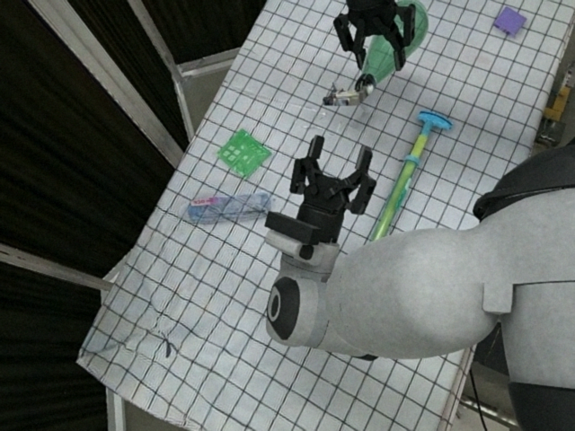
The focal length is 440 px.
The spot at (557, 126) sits 164.2 cm from the camera.
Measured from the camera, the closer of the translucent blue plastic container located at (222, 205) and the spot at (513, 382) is the spot at (513, 382).
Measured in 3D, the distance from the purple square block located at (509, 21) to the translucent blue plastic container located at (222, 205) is 78.9 cm.
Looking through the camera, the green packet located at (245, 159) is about 101.0 cm away.
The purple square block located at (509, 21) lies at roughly 103.0 cm from the camera.
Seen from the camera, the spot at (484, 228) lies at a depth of 33.0 cm.
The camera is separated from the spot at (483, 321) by 31.1 cm.
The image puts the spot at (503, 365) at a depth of 132.8 cm.
